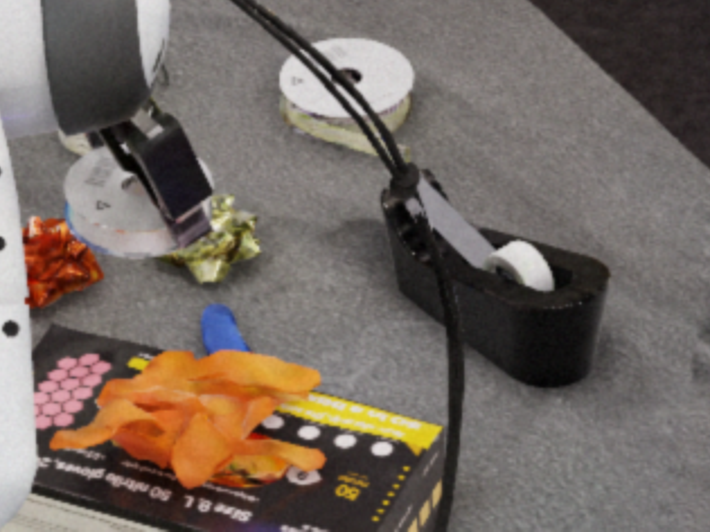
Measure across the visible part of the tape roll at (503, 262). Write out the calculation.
True size: about 3.4 cm
Opposite edges: (491, 254), (549, 271)
Apparent size = sqrt((549 - 491)^2 + (271 - 254)^2) = 60 px
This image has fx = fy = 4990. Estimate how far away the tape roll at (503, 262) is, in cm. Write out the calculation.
Depth = focal length * true size / apparent size = 4990 * 3.4 / 60 = 282.8 cm
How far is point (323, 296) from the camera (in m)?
2.929
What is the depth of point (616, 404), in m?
2.835
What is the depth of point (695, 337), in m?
2.868
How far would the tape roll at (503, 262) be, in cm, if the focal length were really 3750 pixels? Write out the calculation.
Depth = focal length * true size / apparent size = 3750 * 3.4 / 60 = 212.5 cm
